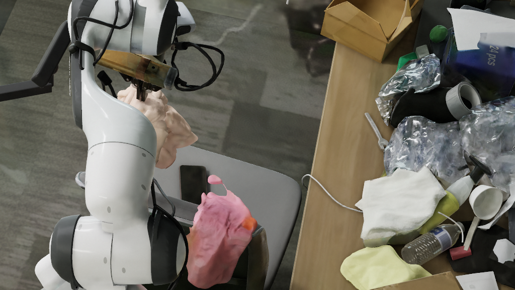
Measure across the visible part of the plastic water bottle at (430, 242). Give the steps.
Physical size ≈ 6.1 cm
Edges: (425, 233), (438, 254)
Size in pixels = √((438 - 425)² + (254 - 233)²) = 25 px
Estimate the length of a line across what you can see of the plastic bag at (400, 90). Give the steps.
Physical size ≈ 22.0 cm
Edges: (378, 108), (439, 60)
Size in pixels = √((439 - 378)² + (108 - 60)²) = 78 px
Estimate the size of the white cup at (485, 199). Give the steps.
Physical size ≈ 8.6 cm
Edges: (479, 218), (490, 186)
Size in pixels = √((490 - 479)² + (218 - 186)²) = 34 px
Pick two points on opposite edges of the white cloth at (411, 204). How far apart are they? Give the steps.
Physical size ≈ 20.4 cm
Edges: (363, 213), (441, 199)
Size in pixels = √((441 - 363)² + (213 - 199)²) = 79 px
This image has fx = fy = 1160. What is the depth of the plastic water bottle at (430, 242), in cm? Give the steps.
Depth = focal length × physical size / size in pixels = 1160 × 6.1 / 25 = 283.0 cm
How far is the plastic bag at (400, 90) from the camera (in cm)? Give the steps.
Depth = focal length × physical size / size in pixels = 1160 × 22.0 / 78 = 327.2 cm
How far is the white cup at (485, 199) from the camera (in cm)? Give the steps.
Depth = focal length × physical size / size in pixels = 1160 × 8.6 / 34 = 293.4 cm
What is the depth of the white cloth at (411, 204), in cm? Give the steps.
Depth = focal length × physical size / size in pixels = 1160 × 20.4 / 79 = 299.5 cm
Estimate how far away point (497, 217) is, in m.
2.975
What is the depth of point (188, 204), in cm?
254.0
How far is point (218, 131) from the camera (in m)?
4.045
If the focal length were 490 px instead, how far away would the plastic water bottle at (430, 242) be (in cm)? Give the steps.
Depth = focal length × physical size / size in pixels = 490 × 6.1 / 25 = 119.6 cm
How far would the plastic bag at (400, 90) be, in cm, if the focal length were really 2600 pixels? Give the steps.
Depth = focal length × physical size / size in pixels = 2600 × 22.0 / 78 = 733.3 cm
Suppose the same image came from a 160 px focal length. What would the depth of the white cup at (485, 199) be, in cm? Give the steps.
Depth = focal length × physical size / size in pixels = 160 × 8.6 / 34 = 40.5 cm
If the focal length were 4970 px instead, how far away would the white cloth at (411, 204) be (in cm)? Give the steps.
Depth = focal length × physical size / size in pixels = 4970 × 20.4 / 79 = 1283.4 cm
